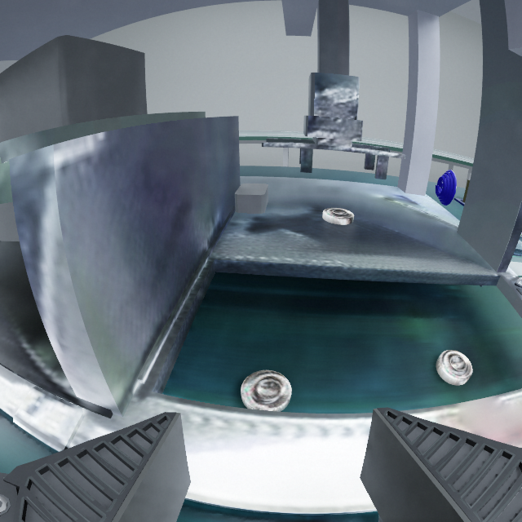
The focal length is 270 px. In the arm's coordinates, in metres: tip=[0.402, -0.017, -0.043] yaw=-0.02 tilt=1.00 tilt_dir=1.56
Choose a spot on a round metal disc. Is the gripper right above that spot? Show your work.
Round metal disc: pixel (345, 218)
Going straight down, the gripper lands at: (273, 472)
Offset right in the image ≈ 0.082 m
Offset up in the image ≈ 0.229 m
Image right, in the arm's axes = (cos(yaw), sin(yaw)) = (cos(-0.02), sin(-0.02)) = (1.000, -0.020)
Image up, in the arm's axes = (-sin(yaw), cos(yaw)) = (0.020, 1.000)
Move = offset right * image right + offset up * image up = 0.082 * (1.000, -0.020) + 0.229 * (0.020, 1.000) = (0.087, 0.227) m
Goal = tip + move = (0.402, -0.017) + (0.087, 0.227) = (0.489, 0.210) m
Length of the move = sqrt(0.087^2 + 0.227^2) = 0.243 m
Lined up (within 0.02 m)? 0.243 >= 0.02, so no
